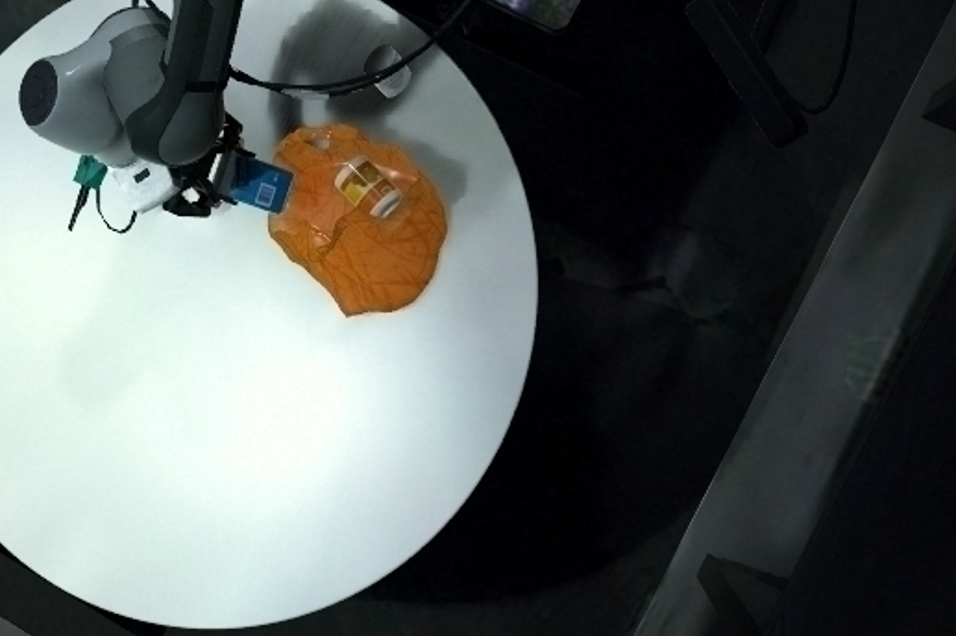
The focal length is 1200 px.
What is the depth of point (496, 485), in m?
2.524
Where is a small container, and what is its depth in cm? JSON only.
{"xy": [235, 176], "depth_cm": 148.0}
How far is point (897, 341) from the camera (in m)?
2.377
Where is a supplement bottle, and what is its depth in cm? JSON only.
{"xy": [363, 178], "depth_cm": 151.5}
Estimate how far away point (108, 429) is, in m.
1.625
